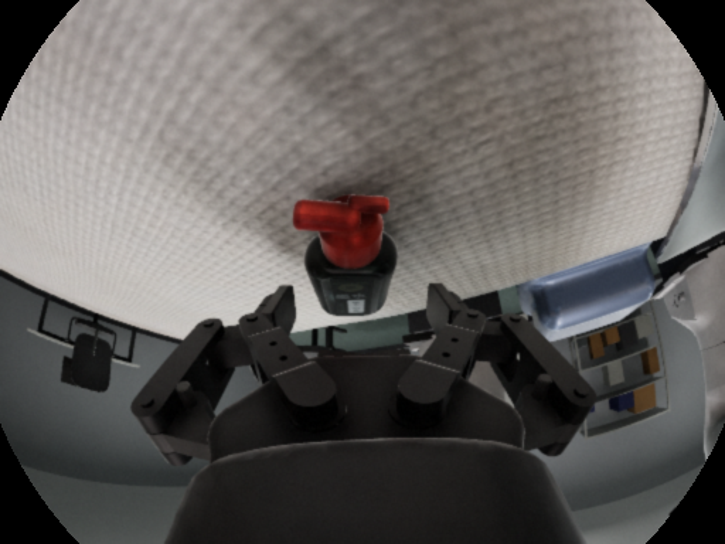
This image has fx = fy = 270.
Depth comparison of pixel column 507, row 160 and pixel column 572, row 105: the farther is pixel column 507, row 160.
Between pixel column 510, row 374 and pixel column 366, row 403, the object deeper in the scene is pixel column 510, row 374.
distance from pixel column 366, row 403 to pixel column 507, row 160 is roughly 11 cm
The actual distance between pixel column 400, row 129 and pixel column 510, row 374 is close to 11 cm.
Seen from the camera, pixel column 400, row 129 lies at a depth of 9 cm.
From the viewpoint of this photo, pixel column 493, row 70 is 6 cm away.
